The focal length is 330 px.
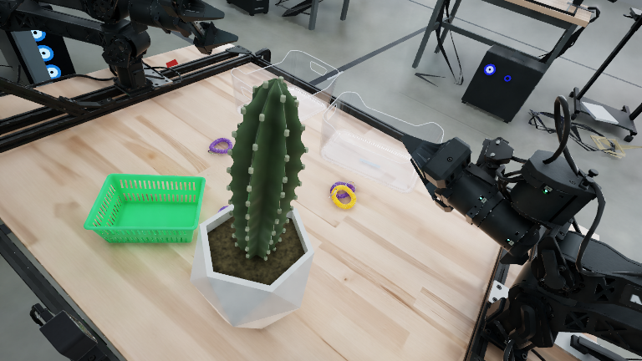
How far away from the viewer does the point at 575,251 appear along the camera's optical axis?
38.0 cm

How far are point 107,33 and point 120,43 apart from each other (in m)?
0.032

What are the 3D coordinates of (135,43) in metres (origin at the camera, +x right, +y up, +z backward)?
(-0.397, 0.293, -0.696)

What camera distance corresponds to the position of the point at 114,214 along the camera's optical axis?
54.8 cm

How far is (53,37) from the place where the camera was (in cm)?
192.3

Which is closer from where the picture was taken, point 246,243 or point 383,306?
point 246,243

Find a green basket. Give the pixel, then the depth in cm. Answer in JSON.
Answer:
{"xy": [173, 219], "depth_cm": 57.2}

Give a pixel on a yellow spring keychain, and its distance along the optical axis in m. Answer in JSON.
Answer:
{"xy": [338, 203], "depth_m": 0.658}

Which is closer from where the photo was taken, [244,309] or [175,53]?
[244,309]

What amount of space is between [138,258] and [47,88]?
0.559 meters

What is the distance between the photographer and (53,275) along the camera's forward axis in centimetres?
47.2

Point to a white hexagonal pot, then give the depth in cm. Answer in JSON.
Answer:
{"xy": [257, 223], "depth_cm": 34.4}

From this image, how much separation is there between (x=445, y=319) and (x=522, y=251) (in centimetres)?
18.5

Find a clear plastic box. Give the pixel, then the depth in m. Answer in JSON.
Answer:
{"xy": [354, 137], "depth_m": 0.844}

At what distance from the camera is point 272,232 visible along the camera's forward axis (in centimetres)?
34.2

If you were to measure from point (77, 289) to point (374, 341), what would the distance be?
43.5cm

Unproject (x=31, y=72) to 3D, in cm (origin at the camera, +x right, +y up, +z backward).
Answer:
(-132.5, 49.5, -149.3)

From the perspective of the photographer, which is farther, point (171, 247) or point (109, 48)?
point (109, 48)

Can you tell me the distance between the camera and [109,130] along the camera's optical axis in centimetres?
70.8

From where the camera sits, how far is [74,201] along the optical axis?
566 mm

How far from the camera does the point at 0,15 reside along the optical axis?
67.8 centimetres
